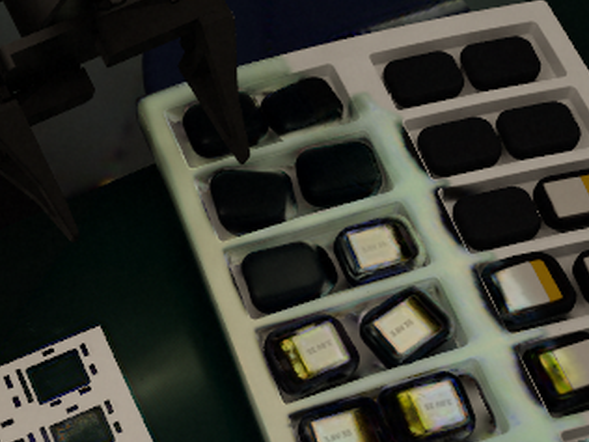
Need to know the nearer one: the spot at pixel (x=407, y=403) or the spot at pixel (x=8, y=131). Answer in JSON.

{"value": "spot at pixel (x=8, y=131)"}

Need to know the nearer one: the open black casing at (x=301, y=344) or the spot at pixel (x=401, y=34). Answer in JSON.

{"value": "open black casing at (x=301, y=344)"}

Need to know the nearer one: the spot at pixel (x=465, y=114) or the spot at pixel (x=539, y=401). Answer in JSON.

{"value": "spot at pixel (x=539, y=401)"}

